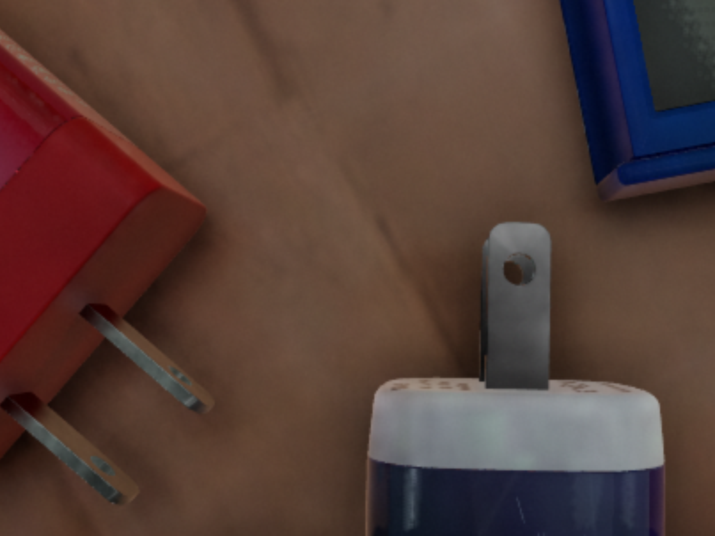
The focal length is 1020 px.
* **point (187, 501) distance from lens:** 12.4 centimetres
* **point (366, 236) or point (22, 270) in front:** point (22, 270)
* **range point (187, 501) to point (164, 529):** 0.4 centimetres
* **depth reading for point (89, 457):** 11.0 centimetres
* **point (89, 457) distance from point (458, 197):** 5.2 centimetres
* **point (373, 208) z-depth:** 12.4 centimetres
